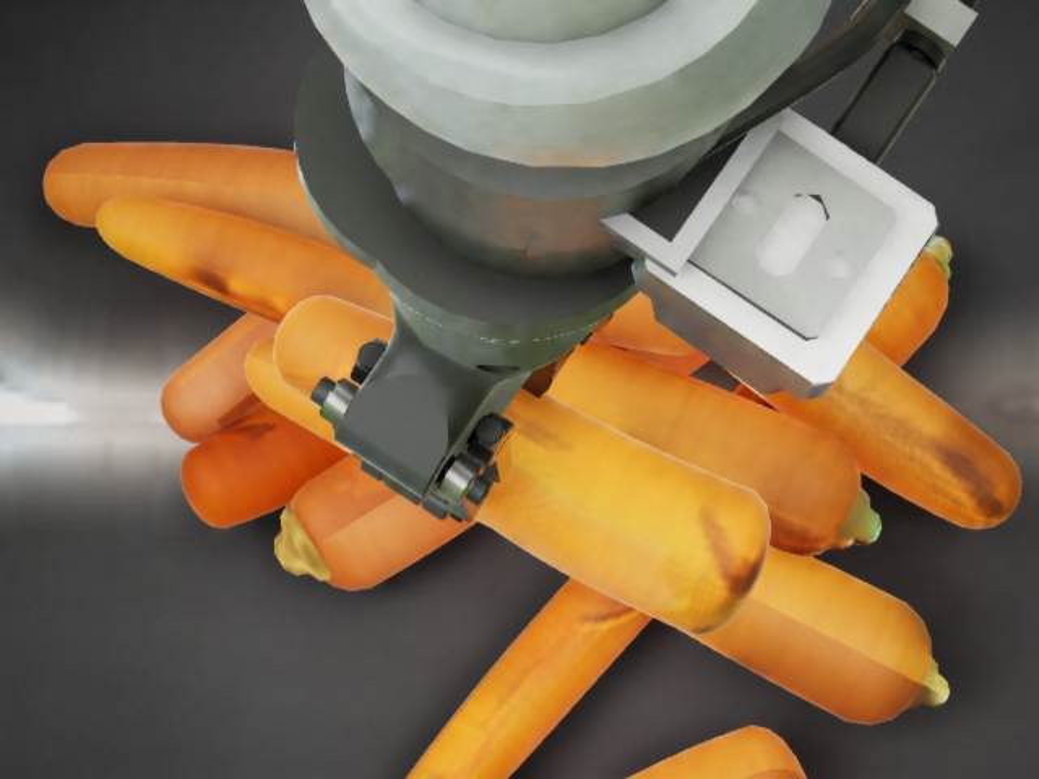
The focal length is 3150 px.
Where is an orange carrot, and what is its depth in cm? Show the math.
Position in the image: (590, 499)
Opposite edges: (589, 585), (653, 448)
Size in the image = √((653 − 589)² + (585 − 448)²) = 151 px
True size ≈ 3.8 cm
Depth = focal length × true size / size in the image = 3150 × 3.8 / 151 = 79.3 cm
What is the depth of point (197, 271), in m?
0.910
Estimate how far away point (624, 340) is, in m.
0.889
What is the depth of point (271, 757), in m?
0.940
